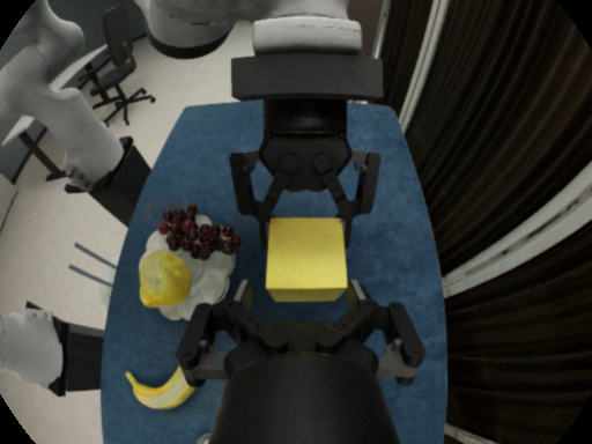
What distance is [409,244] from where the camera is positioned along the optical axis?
14.76 inches

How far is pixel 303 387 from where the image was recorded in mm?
63

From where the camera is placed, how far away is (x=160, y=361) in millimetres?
287

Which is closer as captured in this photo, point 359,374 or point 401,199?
point 359,374

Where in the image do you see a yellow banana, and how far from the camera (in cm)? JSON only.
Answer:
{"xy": [148, 394], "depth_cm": 23.4}

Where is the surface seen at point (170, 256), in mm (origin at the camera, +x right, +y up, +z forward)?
(-165, -45, 278)

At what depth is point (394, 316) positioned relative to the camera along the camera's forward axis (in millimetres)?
138

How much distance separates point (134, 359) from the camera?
28.4cm

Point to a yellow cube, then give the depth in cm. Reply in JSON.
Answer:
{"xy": [318, 249], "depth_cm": 21.0}

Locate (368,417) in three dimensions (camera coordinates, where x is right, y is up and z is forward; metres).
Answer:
(0.023, -0.062, 0.054)

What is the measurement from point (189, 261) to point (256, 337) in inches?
10.29

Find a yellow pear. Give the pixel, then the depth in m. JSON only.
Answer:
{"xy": [162, 271], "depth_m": 0.251}

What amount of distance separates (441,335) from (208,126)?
0.659 m

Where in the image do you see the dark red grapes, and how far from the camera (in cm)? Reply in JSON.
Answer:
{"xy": [191, 235], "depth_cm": 29.5}

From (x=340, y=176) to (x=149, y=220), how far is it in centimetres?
38.7

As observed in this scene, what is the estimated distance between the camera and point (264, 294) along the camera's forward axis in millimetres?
343

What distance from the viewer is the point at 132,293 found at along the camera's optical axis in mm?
338

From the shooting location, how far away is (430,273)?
0.349 meters

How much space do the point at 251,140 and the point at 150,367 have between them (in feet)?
1.601

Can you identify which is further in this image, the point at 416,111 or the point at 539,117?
the point at 416,111

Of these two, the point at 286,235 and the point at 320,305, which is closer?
the point at 286,235
